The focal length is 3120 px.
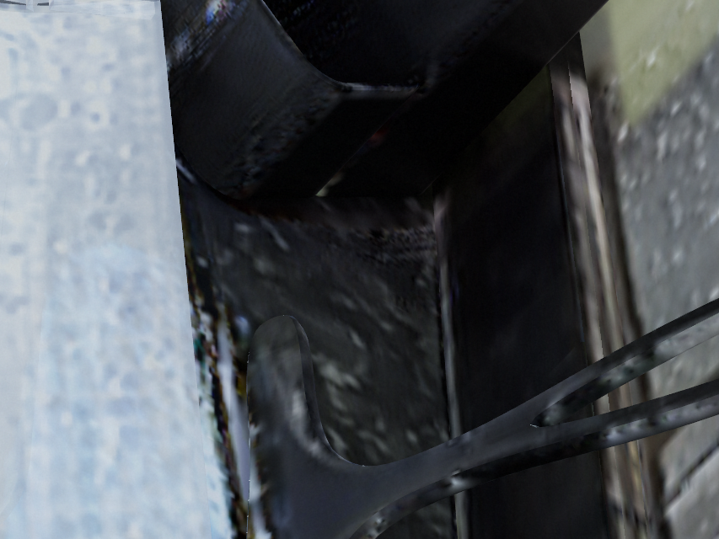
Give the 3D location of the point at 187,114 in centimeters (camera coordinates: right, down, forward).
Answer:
(-4.1, -3.7, 74.6)

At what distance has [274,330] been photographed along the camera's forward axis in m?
0.70

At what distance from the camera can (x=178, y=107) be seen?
0.75m

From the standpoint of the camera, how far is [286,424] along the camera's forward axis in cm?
67.3

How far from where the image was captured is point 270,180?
2.455ft

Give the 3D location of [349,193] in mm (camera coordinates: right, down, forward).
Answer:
(-3, -19, 780)

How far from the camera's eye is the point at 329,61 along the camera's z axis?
76.3 centimetres

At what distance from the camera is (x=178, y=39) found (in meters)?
0.74

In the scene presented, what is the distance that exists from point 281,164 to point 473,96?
0.06 m

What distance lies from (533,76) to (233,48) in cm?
8.6

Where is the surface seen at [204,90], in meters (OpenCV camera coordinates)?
(-0.037, -0.043, 0.742)

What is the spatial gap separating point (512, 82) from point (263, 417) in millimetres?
138

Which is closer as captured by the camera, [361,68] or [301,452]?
[301,452]

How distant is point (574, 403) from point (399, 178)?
0.543 ft

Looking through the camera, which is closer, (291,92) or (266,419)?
(266,419)

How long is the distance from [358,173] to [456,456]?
0.491ft

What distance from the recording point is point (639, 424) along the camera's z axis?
618 mm

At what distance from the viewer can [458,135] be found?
78.5cm

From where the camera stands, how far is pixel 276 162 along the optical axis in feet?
2.43

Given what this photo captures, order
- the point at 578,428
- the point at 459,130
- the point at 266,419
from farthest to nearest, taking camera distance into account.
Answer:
the point at 459,130, the point at 266,419, the point at 578,428

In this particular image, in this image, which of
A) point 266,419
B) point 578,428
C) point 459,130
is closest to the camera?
point 578,428

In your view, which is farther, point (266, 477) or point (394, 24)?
point (394, 24)
